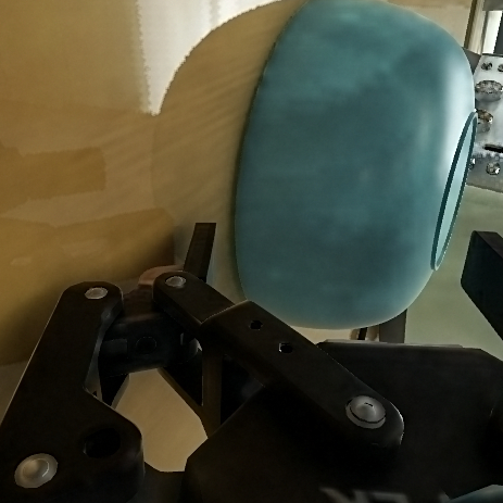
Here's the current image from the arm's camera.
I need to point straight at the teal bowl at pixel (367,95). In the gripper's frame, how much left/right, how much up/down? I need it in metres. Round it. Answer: Right: 0.01 m; up: 0.05 m
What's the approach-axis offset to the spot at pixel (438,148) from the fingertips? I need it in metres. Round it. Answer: Around 0.02 m
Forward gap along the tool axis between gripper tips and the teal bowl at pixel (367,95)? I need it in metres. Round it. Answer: Around 0.02 m
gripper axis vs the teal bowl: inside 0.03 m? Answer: No
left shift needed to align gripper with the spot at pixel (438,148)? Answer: No
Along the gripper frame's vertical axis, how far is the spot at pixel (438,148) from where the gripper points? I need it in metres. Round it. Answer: Up: 0.03 m
